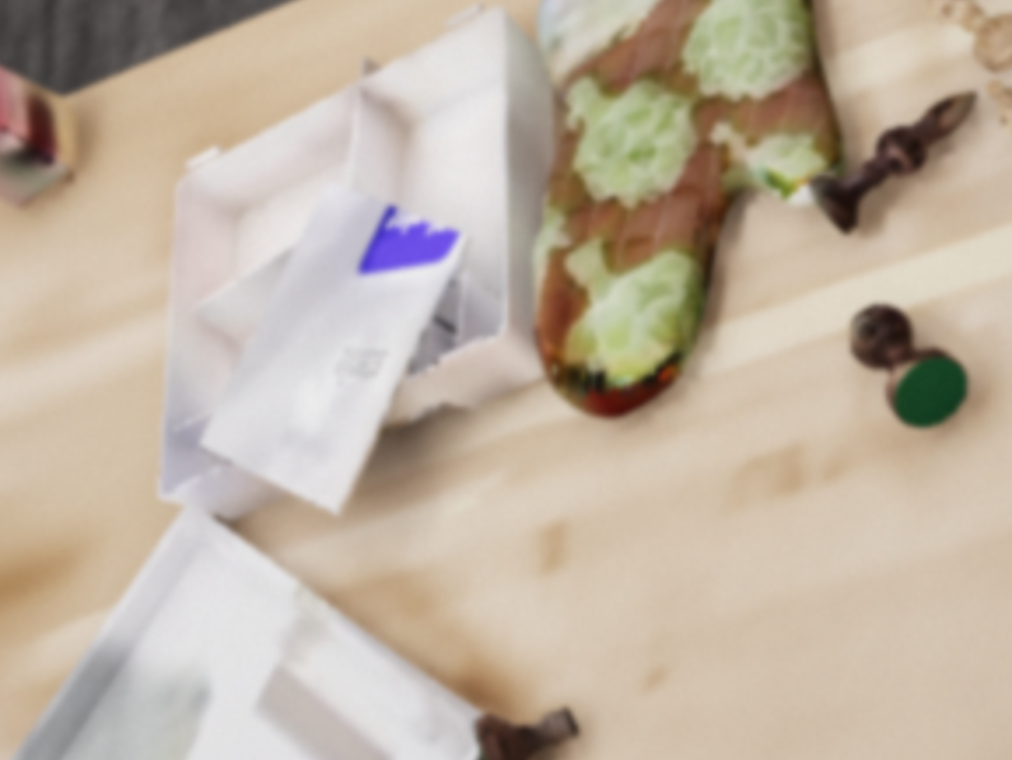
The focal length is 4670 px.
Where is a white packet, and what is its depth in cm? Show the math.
Pixel: (341, 271)
Opposite edges: (269, 479), (400, 210)
Size in pixels = √((400 - 269)² + (479 - 210)²) = 299 px
Physical size ≈ 14.8 cm
Distance from the camera = focal length · physical size / size in pixels = 4670 · 14.8 / 299 = 231.2 cm
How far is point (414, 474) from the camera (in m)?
2.272
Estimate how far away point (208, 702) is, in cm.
228.5
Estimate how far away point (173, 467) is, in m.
2.340
